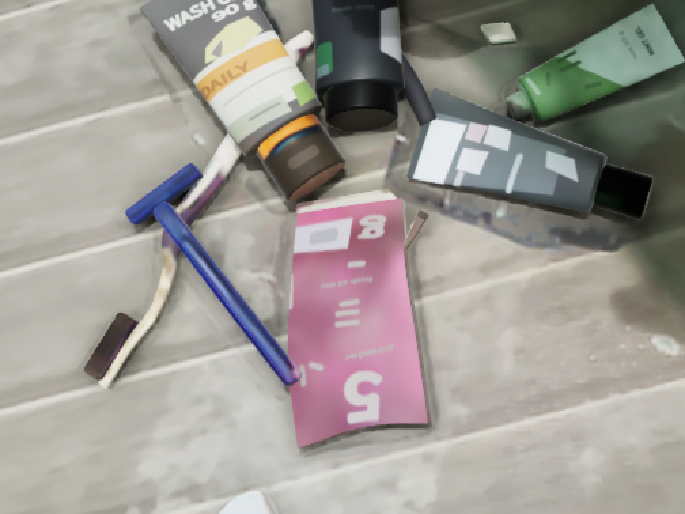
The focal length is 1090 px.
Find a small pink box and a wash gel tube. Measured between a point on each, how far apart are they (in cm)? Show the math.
Small pink box: at (362, 354), depth ~ 48.4 cm
Wash gel tube: at (227, 44), depth ~ 50.0 cm
Gap in the image plane ~ 15.2 cm
Depth gap = 50.0 - 48.4 = 1.6 cm
Distance = sqrt(gap in the image plane**2 + depth gap**2) = sqrt(15.2**2 + 1.6**2) = 15.3 cm
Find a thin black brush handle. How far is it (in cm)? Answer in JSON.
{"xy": [413, 86], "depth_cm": 51.6}
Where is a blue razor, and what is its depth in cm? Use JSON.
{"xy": [200, 263], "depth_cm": 49.7}
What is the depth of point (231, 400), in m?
0.501
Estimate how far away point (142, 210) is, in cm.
50.9
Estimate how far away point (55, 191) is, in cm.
53.2
